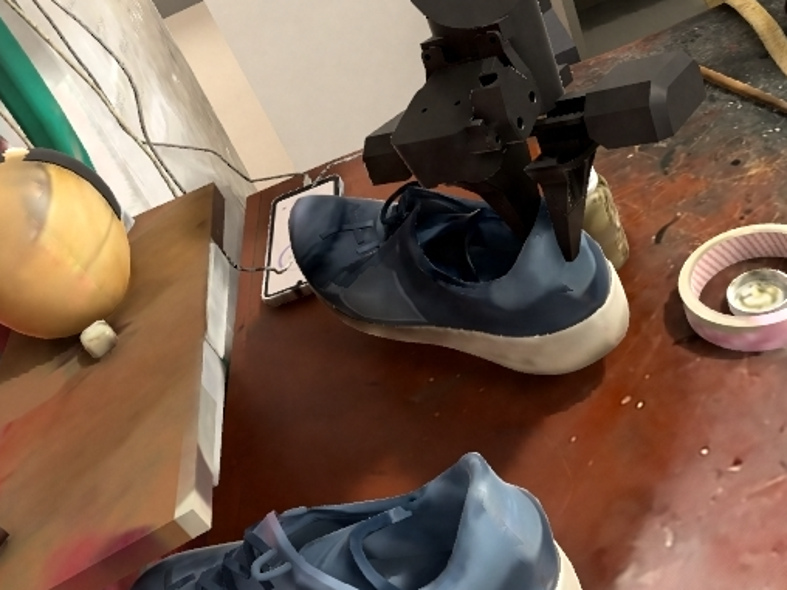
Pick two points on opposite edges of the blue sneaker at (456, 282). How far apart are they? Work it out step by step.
Physical span ≈ 10.6 cm
Edge pixels: (450, 348), (466, 198)
Apparent span = √((466 - 450)² + (348 - 198)²) = 151 px
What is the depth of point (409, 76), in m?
2.141
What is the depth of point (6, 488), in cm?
48.7
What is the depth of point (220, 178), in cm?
98.0
